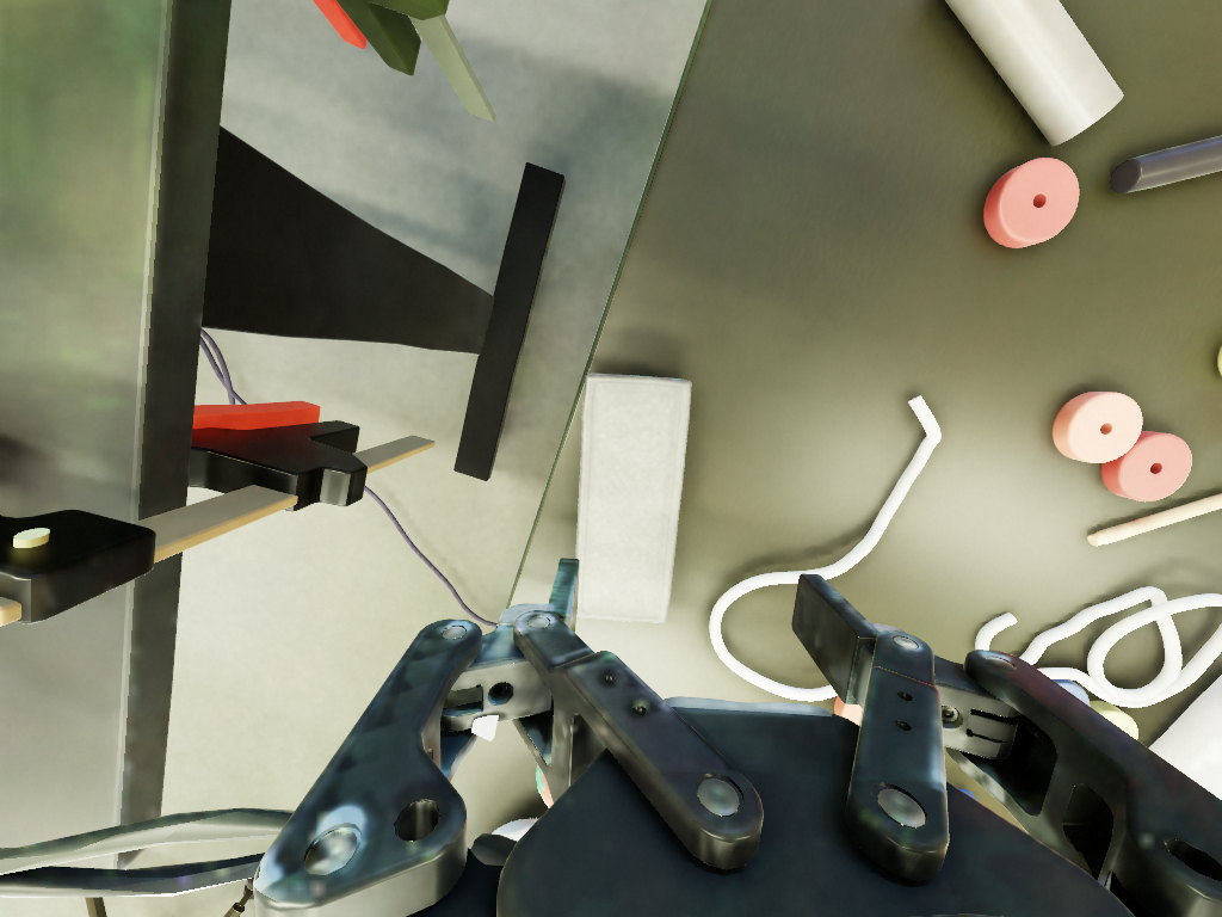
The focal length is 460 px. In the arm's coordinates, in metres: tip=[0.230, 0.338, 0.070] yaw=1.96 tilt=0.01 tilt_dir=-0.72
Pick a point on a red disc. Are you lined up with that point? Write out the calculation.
Red disc: pixel (1155, 461)
Spot straight below the gripper: (664, 522)
Gap right in the picture ≈ 0.254 m
Gap up in the picture ≈ 0.044 m
Picture right, in the arm's axes = (cos(yaw), sin(yaw)) = (cos(1.96), sin(1.96)) = (-0.379, 0.925)
Picture up, in the arm's axes = (-sin(yaw), cos(yaw)) = (-0.925, -0.379)
Move = gap right · picture right + gap up · picture up = 0.254 · (-0.379, 0.925) + 0.044 · (-0.925, -0.379) = (-0.137, 0.218) m
Target = tip + move = (0.230, 0.338) + (-0.137, 0.218) = (0.093, 0.556) m
Distance to move = √((-0.137)² + 0.218²) = 0.257 m
Lined up (within 0.02 m)? 0.257 ≥ 0.02, so no
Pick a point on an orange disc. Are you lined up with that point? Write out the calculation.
Orange disc: pixel (1093, 423)
Spot straight below the gripper: (664, 522)
Gap right in the picture ≈ 0.217 m
Gap up in the picture ≈ 0.061 m
Picture right, in the arm's axes = (cos(yaw), sin(yaw)) = (cos(1.96), sin(1.96)) = (-0.379, 0.925)
Picture up, in the arm's axes = (-sin(yaw), cos(yaw)) = (-0.925, -0.379)
Move = gap right · picture right + gap up · picture up = 0.217 · (-0.379, 0.925) + 0.061 · (-0.925, -0.379) = (-0.139, 0.178) m
Target = tip + move = (0.230, 0.338) + (-0.139, 0.178) = (0.091, 0.516) m
Distance to move = √((-0.139)² + 0.178²) = 0.226 m
Lined up (within 0.02 m)? 0.226 ≥ 0.02, so no
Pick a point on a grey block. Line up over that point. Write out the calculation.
Grey block: pixel (622, 448)
Spot straight below the gripper: (664, 522)
Gap right in the picture ≈ -0.023 m
Gap up in the picture ≈ 0.035 m
Picture right, in the arm's axes = (cos(yaw), sin(yaw)) = (cos(1.96), sin(1.96)) = (-0.379, 0.925)
Picture up, in the arm's axes = (-sin(yaw), cos(yaw)) = (-0.925, -0.379)
Move = gap right · picture right + gap up · picture up = -0.023 · (-0.379, 0.925) + 0.035 · (-0.925, -0.379) = (-0.024, -0.035) m
Target = tip + move = (0.230, 0.338) + (-0.024, -0.035) = (0.206, 0.303) m
Distance to move = √((-0.024)² + (-0.035)²) = 0.042 m
Lined up to begin with (within 0.02 m)? 0.042 ≥ 0.02, so no
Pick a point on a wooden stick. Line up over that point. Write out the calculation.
Wooden stick: pixel (1204, 503)
Spot straight below the gripper: (664, 522)
Gap right in the picture ≈ 0.293 m
Gap up in the picture ≈ 0.022 m
Picture right, in the arm's axes = (cos(yaw), sin(yaw)) = (cos(1.96), sin(1.96)) = (-0.379, 0.925)
Picture up, in the arm's axes = (-sin(yaw), cos(yaw)) = (-0.925, -0.379)
Move = gap right · picture right + gap up · picture up = 0.293 · (-0.379, 0.925) + 0.022 · (-0.925, -0.379) = (-0.131, 0.263) m
Target = tip + move = (0.230, 0.338) + (-0.131, 0.263) = (0.099, 0.601) m
Distance to move = √((-0.131)² + 0.263²) = 0.294 m
Lined up to begin with (within 0.02 m)? 0.294 ≥ 0.02, so no
